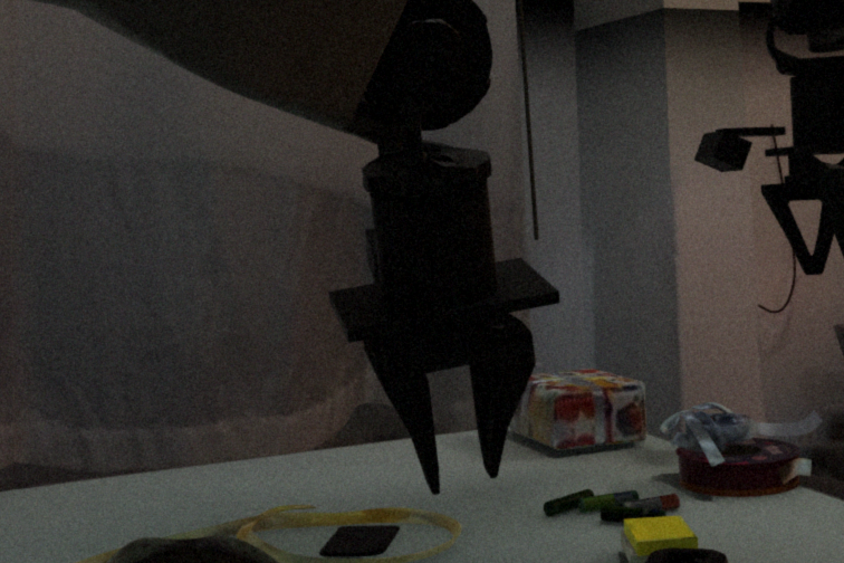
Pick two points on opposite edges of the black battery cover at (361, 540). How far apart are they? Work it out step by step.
Actual size ≈ 4.2 cm
Edge pixels: (327, 542), (392, 540)
Apparent size = √((392 - 327)² + (542 - 540)²) = 65 px
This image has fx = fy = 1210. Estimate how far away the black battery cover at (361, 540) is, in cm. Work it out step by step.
Depth = focal length × actual size / apparent size = 1210 × 4.2 / 65 = 78.2 cm
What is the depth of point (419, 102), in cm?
53.8
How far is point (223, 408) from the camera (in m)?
1.339
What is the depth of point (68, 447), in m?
1.289
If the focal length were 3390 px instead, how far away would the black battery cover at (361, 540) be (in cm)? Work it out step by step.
Depth = focal length × actual size / apparent size = 3390 × 4.2 / 65 = 219.0 cm
